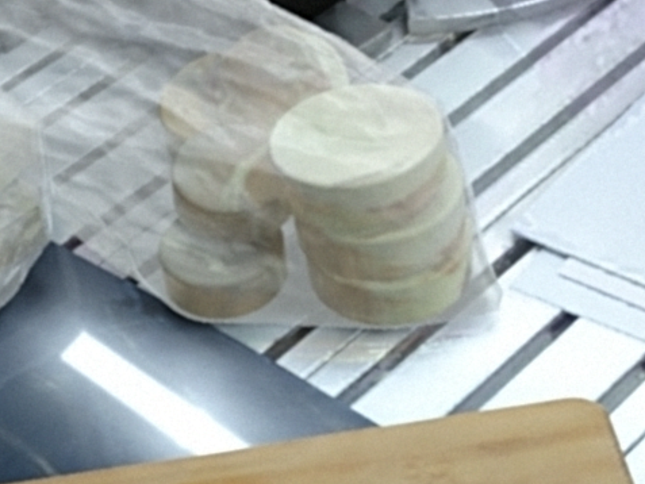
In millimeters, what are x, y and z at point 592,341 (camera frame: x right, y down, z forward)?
(108, 40, 675)

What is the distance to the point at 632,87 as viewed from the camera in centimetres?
79.4

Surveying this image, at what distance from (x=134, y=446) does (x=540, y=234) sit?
196 mm

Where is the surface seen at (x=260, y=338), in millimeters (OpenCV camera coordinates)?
(-26, 40, 692)

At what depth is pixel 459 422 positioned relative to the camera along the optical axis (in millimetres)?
622

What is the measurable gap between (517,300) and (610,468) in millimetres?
113

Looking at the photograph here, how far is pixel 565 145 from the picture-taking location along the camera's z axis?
767mm

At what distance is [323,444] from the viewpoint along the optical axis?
0.620m

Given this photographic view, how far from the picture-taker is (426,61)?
2.755 feet

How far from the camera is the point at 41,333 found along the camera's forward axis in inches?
27.70

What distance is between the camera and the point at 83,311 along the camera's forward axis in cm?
71.1

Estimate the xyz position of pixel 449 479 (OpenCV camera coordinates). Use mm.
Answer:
(45, 85, 602)

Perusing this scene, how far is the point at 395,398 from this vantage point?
0.661 meters

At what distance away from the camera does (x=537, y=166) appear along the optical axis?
0.757m
